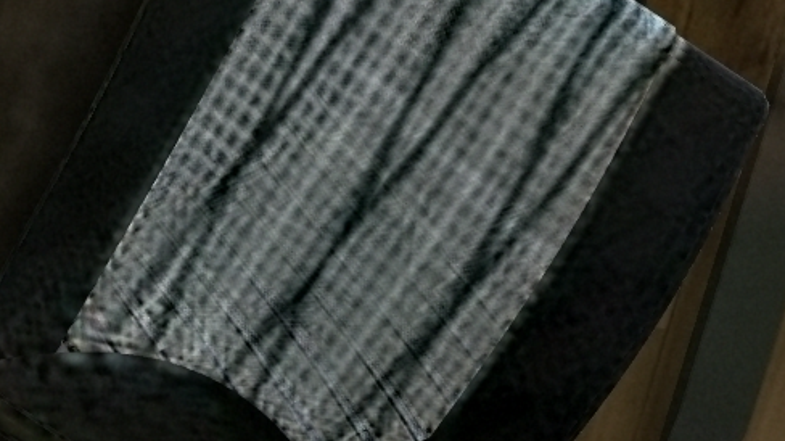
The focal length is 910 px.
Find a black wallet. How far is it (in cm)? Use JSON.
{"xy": [235, 340], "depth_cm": 14.2}
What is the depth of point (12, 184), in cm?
16.1
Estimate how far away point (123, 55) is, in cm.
14.1
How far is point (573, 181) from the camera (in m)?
0.130
